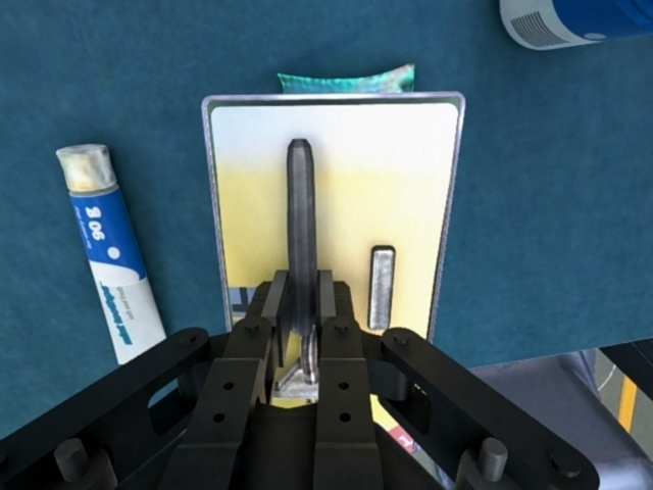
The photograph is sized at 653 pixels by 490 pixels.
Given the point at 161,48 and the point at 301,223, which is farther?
the point at 161,48

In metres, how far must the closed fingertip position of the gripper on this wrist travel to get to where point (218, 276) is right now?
0.177

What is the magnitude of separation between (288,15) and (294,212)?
0.546 ft

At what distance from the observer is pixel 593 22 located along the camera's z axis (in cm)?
16.6

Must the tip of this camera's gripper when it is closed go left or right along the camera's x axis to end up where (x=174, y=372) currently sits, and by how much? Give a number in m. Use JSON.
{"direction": "left", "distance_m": 0.032}

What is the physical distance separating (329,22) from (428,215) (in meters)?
0.163

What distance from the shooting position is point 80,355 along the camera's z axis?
34.5 cm

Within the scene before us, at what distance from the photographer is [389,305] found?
0.534ft

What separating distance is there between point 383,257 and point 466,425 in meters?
0.077

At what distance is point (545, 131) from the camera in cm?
26.5

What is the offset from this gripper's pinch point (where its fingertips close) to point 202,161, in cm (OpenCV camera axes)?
(-8.3, -8.4, 11.7)

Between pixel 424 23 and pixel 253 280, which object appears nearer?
pixel 253 280

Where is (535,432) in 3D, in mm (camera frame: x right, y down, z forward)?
(46, 41, 81)

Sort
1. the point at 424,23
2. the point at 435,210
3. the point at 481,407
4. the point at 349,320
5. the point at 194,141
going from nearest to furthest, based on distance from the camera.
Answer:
the point at 481,407, the point at 349,320, the point at 435,210, the point at 424,23, the point at 194,141

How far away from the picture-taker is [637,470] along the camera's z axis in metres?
0.388

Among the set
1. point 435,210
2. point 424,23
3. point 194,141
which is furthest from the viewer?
point 194,141

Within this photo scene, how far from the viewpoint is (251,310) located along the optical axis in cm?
13.3

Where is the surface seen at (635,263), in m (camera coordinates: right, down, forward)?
(0.260, 0.016, 0.309)

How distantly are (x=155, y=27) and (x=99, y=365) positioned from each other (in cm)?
29.9

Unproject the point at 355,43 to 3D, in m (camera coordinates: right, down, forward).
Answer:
(0.019, -0.133, 0.242)

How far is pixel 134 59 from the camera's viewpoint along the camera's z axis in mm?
245

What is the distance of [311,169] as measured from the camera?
0.135m

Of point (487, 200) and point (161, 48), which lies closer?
point (161, 48)

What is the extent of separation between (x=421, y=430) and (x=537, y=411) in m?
0.464

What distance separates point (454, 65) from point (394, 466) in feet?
0.820

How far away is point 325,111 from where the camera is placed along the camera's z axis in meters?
0.132

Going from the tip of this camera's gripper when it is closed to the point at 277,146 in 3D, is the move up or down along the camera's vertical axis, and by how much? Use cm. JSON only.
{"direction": "up", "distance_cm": 5.9}
